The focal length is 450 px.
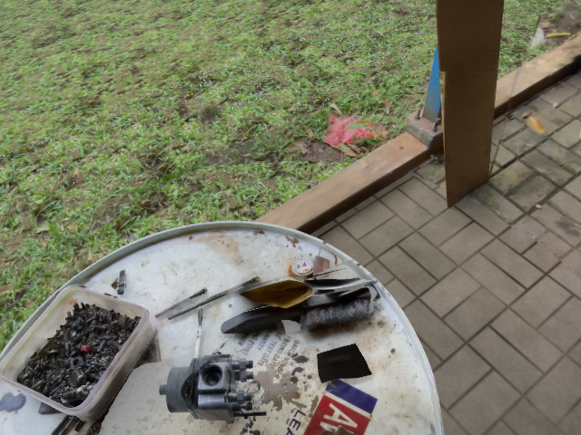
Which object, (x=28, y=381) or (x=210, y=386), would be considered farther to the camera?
(x=28, y=381)

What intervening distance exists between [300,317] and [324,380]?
8.9cm

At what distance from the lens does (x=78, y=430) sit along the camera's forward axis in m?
0.559

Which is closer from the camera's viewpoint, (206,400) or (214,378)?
(206,400)

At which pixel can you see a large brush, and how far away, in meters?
(329, 307), 0.634 meters

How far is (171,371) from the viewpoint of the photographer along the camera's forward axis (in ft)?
1.739

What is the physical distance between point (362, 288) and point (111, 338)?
35.6 cm

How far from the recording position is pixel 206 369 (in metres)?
0.514

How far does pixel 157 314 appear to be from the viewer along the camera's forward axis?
0.657 m

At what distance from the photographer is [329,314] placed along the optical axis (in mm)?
627

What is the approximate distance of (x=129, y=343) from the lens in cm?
57.6

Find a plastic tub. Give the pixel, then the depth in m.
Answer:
(90,412), 0.550 m

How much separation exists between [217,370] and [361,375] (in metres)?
0.190

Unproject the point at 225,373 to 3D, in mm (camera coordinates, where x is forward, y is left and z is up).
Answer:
(515, 74, -178)

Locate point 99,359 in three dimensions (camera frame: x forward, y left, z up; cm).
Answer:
(60.0, 25.3, -18.8)

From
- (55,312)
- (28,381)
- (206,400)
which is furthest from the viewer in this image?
(55,312)

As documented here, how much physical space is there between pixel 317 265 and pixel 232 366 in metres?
0.224

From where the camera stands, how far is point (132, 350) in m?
0.595

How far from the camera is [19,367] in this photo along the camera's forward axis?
59.4 cm
